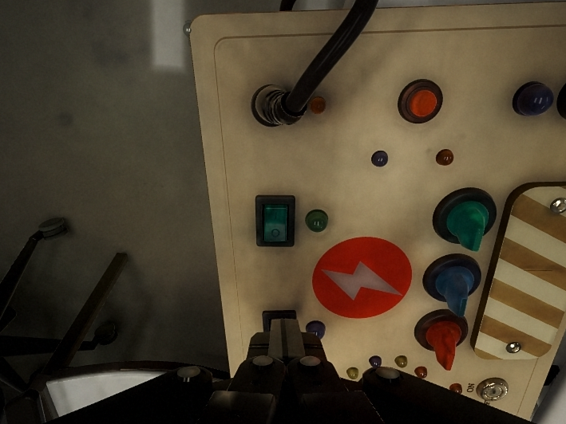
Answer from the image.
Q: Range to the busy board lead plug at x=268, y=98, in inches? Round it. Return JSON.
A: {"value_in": 4}
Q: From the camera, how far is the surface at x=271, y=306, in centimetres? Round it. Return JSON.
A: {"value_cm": 16}
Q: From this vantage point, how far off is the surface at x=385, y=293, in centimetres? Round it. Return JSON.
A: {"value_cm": 15}
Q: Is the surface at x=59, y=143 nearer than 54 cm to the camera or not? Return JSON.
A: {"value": false}
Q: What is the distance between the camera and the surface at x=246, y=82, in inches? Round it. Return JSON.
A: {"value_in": 5}
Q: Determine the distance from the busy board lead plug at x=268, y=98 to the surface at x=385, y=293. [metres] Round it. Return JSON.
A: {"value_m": 0.10}
